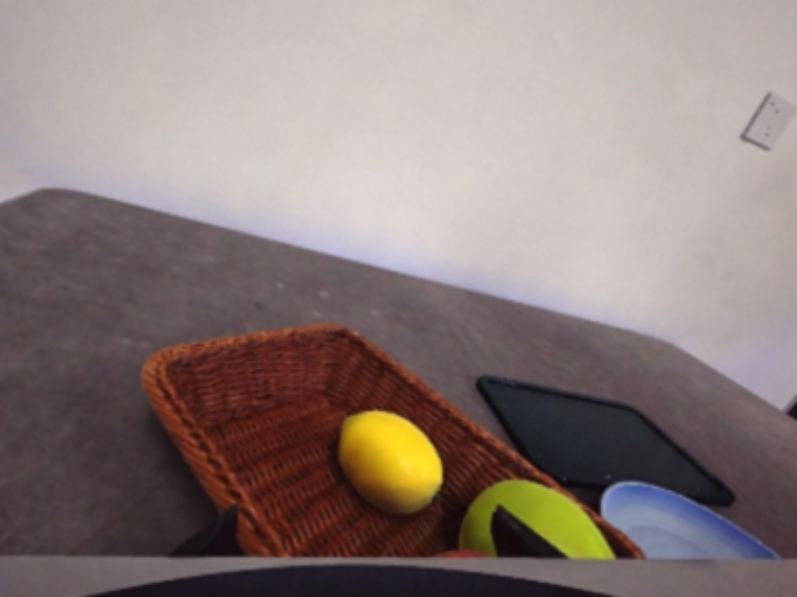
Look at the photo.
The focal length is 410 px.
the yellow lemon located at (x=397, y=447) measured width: 6 cm.
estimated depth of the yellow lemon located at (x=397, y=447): 26 cm.
